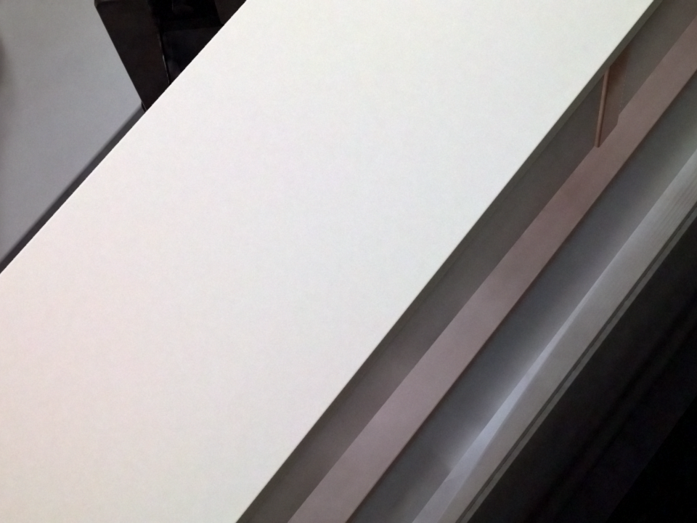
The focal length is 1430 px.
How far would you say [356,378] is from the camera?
1.547 feet

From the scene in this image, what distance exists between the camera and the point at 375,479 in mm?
591

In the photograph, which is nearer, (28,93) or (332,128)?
(332,128)

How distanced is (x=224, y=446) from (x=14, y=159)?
684 mm

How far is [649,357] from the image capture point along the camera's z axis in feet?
3.88

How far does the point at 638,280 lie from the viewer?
893 millimetres

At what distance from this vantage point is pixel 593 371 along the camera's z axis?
93.6cm

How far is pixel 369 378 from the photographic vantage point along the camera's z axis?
0.56 meters

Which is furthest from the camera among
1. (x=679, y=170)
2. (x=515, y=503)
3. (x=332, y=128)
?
(x=515, y=503)

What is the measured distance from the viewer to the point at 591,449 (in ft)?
4.05

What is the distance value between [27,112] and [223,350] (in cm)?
68.5

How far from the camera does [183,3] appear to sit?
604 mm

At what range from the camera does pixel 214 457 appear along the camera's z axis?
1.516 feet

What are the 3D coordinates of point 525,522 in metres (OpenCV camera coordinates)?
(0.141, 0.208, 1.130)

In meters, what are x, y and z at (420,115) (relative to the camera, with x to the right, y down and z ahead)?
(0.025, -0.051, 0.500)

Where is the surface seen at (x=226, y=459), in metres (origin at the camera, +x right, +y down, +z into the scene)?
(-0.039, 0.064, 0.461)

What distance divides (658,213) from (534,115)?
0.43 meters

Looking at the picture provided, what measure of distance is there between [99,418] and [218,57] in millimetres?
138

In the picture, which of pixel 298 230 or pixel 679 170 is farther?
pixel 679 170

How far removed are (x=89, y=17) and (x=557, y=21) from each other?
697 millimetres

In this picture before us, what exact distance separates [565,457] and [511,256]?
0.51 m

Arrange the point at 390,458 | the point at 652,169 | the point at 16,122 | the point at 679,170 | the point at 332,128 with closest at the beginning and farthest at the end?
the point at 332,128 → the point at 390,458 → the point at 652,169 → the point at 679,170 → the point at 16,122
